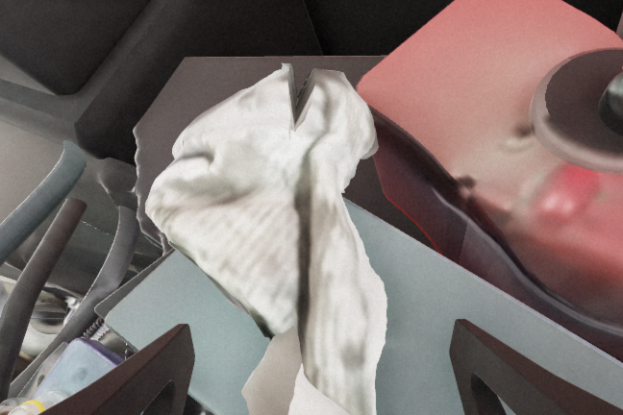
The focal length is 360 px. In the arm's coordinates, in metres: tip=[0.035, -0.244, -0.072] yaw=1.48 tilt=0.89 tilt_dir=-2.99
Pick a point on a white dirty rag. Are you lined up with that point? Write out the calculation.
White dirty rag: at (238, 191)
Spot straight below the gripper: (328, 338)
Gap right in the image ≈ -0.026 m
Gap up in the image ≈ 0.048 m
Image right, in the arm's axes = (cos(yaw), sin(yaw)) = (cos(1.48), sin(1.48)) = (0.091, 0.996)
Image up, in the arm's axes = (-sin(yaw), cos(yaw)) = (-0.996, 0.091)
Move = gap right · image right + gap up · image up = -0.026 · (0.091, 0.996) + 0.048 · (-0.996, 0.091) = (-0.050, -0.022) m
New position = tip + move = (0.035, -0.244) + (-0.050, -0.022) = (-0.015, -0.266) m
Distance to move = √((-0.050)² + (-0.022)²) = 0.055 m
Lined up (within 0.02 m)? 0.055 ≥ 0.02, so no
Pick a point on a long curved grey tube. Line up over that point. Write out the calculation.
Long curved grey tube: at (25, 293)
Spot straight below the gripper: (328, 338)
Gap right in the image ≈ -0.262 m
Gap up in the image ≈ 0.049 m
Image right, in the arm's axes = (cos(yaw), sin(yaw)) = (cos(1.48), sin(1.48)) = (0.091, 0.996)
Image up, in the arm's axes = (-sin(yaw), cos(yaw)) = (-0.996, 0.091)
Move = gap right · image right + gap up · image up = -0.262 · (0.091, 0.996) + 0.049 · (-0.996, 0.091) = (-0.073, -0.256) m
New position = tip + move = (0.035, -0.244) + (-0.073, -0.256) = (-0.038, -0.500) m
Distance to move = √((-0.073)² + (-0.256)²) = 0.266 m
Lined up already (within 0.02 m)? 0.266 ≥ 0.02, so no
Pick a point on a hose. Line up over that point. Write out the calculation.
Hose: at (37, 210)
Spot straight below the gripper: (328, 338)
Gap right in the image ≈ -0.302 m
Gap up in the image ≈ 0.130 m
Image right, in the arm's axes = (cos(yaw), sin(yaw)) = (cos(1.48), sin(1.48)) = (0.091, 0.996)
Image up, in the arm's axes = (-sin(yaw), cos(yaw)) = (-0.996, 0.091)
Move = gap right · image right + gap up · image up = -0.302 · (0.091, 0.996) + 0.130 · (-0.996, 0.091) = (-0.157, -0.289) m
New position = tip + move = (0.035, -0.244) + (-0.157, -0.289) = (-0.122, -0.533) m
Distance to move = √((-0.157)² + (-0.289)²) = 0.329 m
Lined up already (within 0.02 m)? 0.329 ≥ 0.02, so no
